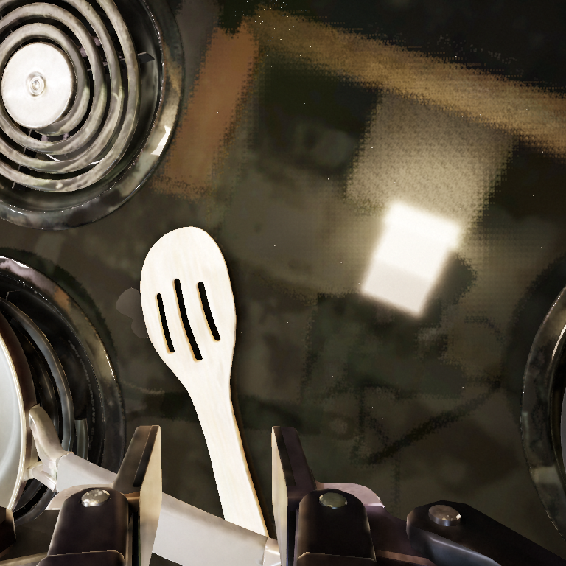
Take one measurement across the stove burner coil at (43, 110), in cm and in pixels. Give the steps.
Actual size ≈ 11.7 cm
Edge pixels: (43, 2), (43, 190)
Size in the image = 190 − 2 = 188 px
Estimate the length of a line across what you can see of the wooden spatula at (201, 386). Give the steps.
Actual size ≈ 17.2 cm
Edge pixels: (175, 229), (222, 510)
Size in the image = √((222 − 175)² + (510 − 229)²) = 285 px
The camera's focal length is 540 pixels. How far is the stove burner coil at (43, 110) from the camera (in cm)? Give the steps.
Distance from the camera = focal length × actual size ÷ size in the image = 540 × 11.7 ÷ 188 = 33.6 cm
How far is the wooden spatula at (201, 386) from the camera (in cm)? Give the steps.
Distance from the camera = focal length × actual size ÷ size in the image = 540 × 17.2 ÷ 285 = 32.6 cm
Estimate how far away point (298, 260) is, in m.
0.316
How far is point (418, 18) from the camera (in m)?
0.290
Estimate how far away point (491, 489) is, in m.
0.293
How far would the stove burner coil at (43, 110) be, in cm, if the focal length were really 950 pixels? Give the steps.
Distance from the camera = focal length × actual size ÷ size in the image = 950 × 11.7 ÷ 188 = 59.1 cm
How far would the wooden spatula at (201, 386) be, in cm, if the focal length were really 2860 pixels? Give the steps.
Distance from the camera = focal length × actual size ÷ size in the image = 2860 × 17.2 ÷ 285 = 172.6 cm
